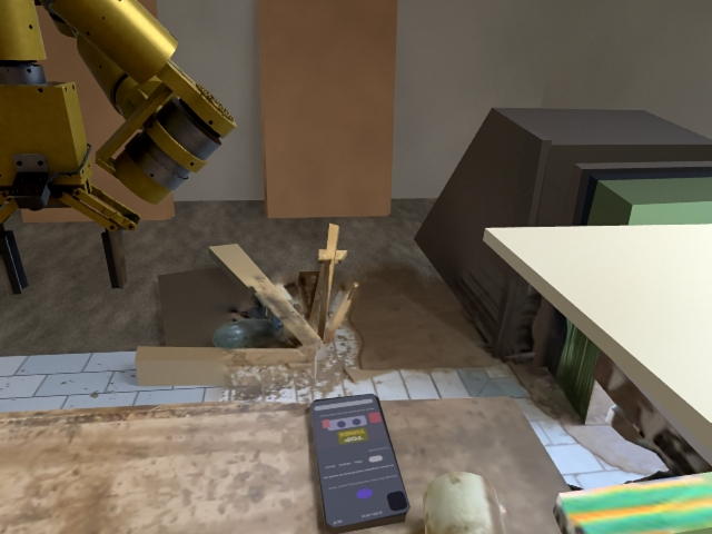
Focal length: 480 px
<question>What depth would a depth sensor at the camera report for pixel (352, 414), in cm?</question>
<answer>54.8</answer>
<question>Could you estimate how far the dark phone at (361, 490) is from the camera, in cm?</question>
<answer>45.7</answer>
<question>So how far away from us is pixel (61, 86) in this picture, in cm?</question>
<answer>44.0</answer>
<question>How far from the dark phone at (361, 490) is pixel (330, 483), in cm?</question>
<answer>3.0</answer>
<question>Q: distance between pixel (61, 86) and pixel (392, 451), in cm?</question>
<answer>47.9</answer>
